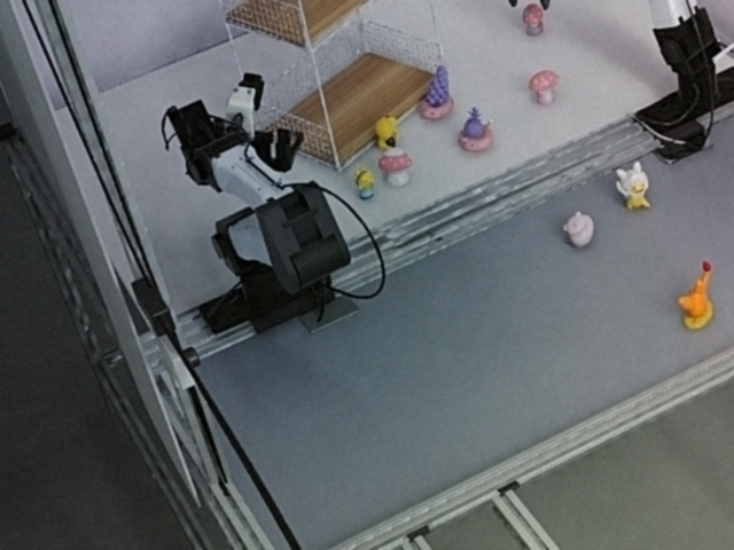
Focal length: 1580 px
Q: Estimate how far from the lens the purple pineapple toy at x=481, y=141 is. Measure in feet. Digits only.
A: 8.6
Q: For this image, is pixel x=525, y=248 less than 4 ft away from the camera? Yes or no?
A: No
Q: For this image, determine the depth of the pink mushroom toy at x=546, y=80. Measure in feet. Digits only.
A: 8.8
